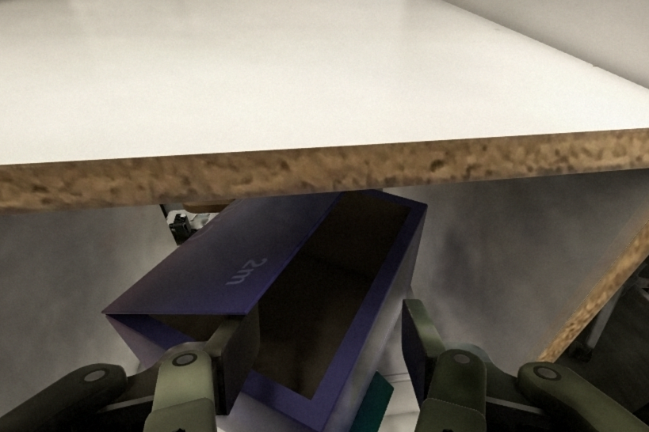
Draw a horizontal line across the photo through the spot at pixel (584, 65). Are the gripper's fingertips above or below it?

below

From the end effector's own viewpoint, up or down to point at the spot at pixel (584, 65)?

up

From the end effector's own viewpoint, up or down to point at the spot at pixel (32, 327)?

down

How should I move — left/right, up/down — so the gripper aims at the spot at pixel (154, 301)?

8.0 centimetres to the left, 0.0 centimetres up

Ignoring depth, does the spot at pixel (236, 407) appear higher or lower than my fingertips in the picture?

lower

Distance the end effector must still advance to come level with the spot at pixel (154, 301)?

approx. 1.6 centimetres

